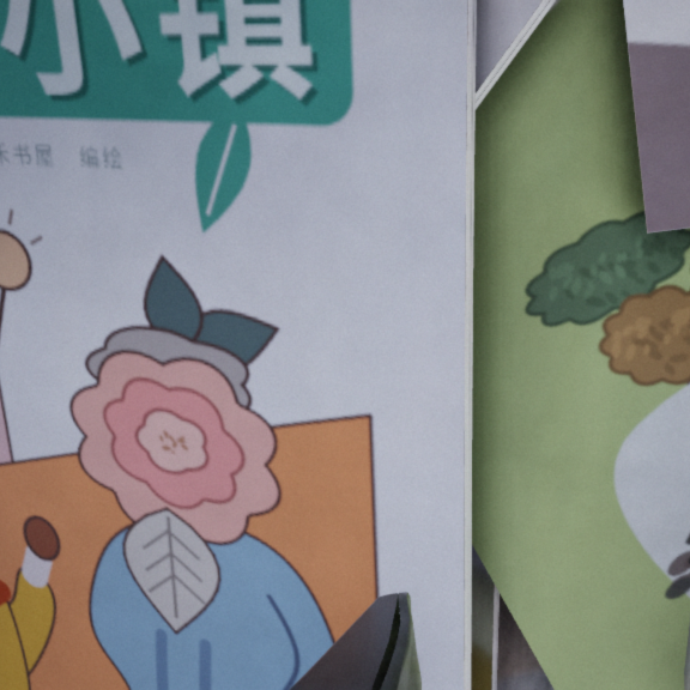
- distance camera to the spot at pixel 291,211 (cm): 13.4
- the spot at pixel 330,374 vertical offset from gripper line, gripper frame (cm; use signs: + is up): +1.0
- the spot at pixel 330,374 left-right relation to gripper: left
